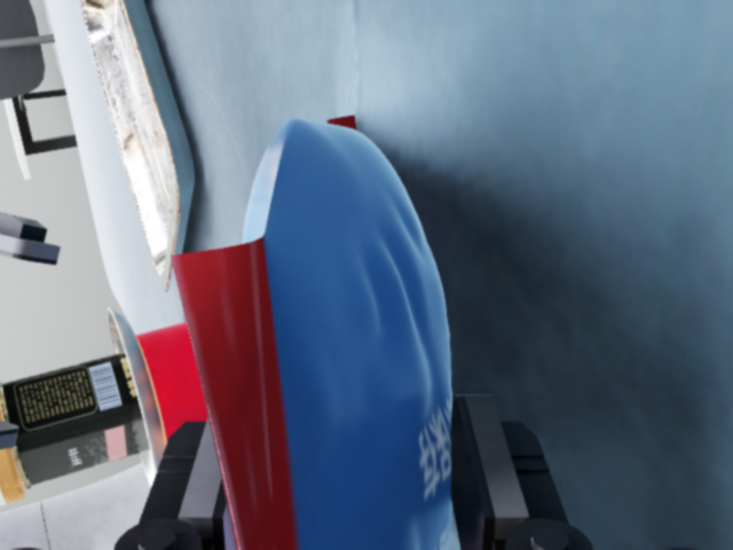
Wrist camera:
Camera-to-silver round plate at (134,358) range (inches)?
The silver round plate at (134,358) sits 22.2 inches from the camera.
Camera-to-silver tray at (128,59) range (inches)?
The silver tray at (128,59) sits 24.8 inches from the camera.
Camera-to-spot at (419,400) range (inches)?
The spot at (419,400) sits 6.2 inches from the camera.
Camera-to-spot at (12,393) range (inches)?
The spot at (12,393) sits 21.8 inches from the camera.
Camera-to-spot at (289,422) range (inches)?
The spot at (289,422) sits 4.8 inches from the camera.
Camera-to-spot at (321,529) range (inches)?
The spot at (321,529) sits 5.0 inches from the camera.
